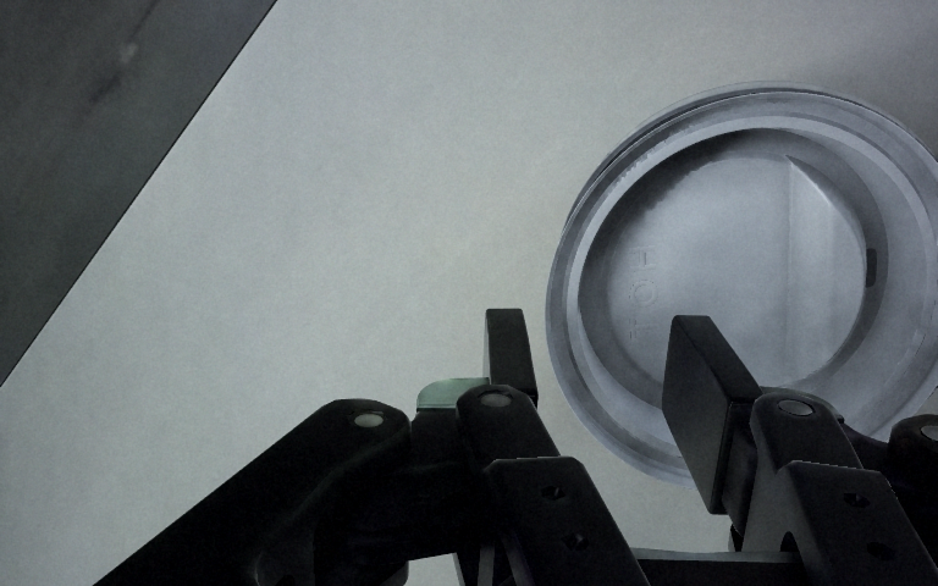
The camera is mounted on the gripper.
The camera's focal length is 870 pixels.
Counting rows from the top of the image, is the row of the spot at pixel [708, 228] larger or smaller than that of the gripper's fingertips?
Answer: The row number is smaller for the spot at pixel [708, 228].
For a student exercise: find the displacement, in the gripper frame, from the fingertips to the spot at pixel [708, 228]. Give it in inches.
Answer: Shift 1.2 inches to the right, 0.7 inches up and 1.2 inches forward.
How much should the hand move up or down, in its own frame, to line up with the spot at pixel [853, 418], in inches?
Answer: You need 0.9 inches down.
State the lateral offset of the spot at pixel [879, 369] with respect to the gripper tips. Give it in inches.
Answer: Should be 2.7 inches to the right.
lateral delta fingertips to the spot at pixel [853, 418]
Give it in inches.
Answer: That's 2.5 inches to the right.
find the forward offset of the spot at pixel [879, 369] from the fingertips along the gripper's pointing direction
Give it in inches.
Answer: 0.8 inches or so.
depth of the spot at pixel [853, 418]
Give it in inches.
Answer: 7.8 inches from the camera.
